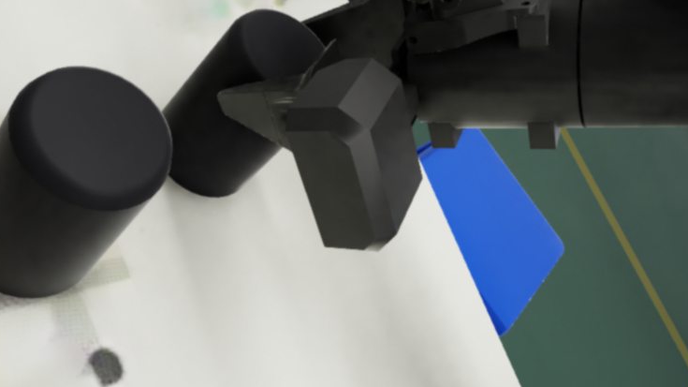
Query: how far away is pixel (19, 17) from the camera in this shot
(in cm) Round it. Format: JSON
Result: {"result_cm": 35}
Query: Of the two, the black cylinder at (65, 136) and pixel (7, 109), which is closest to the camera? Format: JSON
Result: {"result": "black cylinder at (65, 136)"}
Query: At what distance from the camera does pixel (600, 81) appear? (in cm) Round it. Format: JSON
Result: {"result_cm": 24}
Query: How far from the camera would you say pixel (289, 118) is? (in cm) Round it. Format: JSON
Result: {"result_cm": 22}
Query: For this photo, is pixel (32, 353) or pixel (37, 211) closer to the camera? Format: JSON
Result: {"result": "pixel (37, 211)"}
